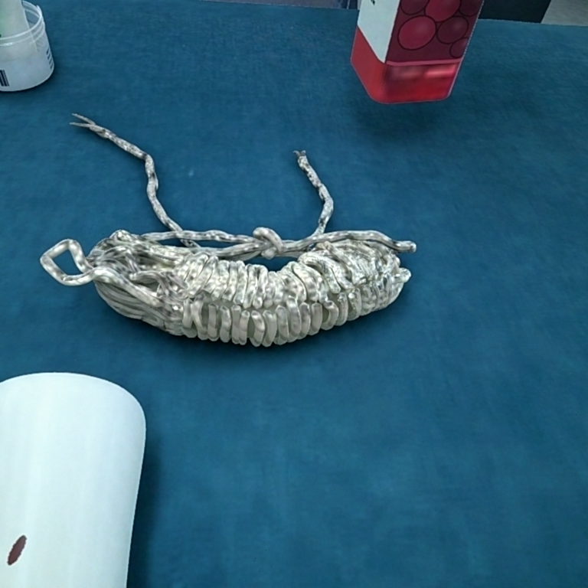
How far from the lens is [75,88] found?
1.306ft

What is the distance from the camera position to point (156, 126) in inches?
15.05

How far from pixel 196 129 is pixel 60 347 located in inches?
7.27

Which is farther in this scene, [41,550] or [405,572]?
[405,572]

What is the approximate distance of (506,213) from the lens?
1.205ft

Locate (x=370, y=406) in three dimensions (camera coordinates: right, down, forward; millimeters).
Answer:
(37, 54, 272)

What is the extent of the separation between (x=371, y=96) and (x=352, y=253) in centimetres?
13.3

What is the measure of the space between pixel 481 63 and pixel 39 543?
477 millimetres

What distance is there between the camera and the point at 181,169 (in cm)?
35.9

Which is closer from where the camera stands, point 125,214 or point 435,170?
point 125,214

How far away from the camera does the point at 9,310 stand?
0.283 m

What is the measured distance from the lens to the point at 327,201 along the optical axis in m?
0.334

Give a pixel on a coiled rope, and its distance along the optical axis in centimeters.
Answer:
(157,292), 25.6 centimeters

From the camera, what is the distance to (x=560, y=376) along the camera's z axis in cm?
29.4

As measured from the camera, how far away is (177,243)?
321mm

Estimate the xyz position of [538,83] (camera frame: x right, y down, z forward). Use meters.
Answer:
(0.205, -0.176, 0.470)

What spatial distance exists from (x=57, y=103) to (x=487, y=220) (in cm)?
30.0

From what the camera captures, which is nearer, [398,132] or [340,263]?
[340,263]
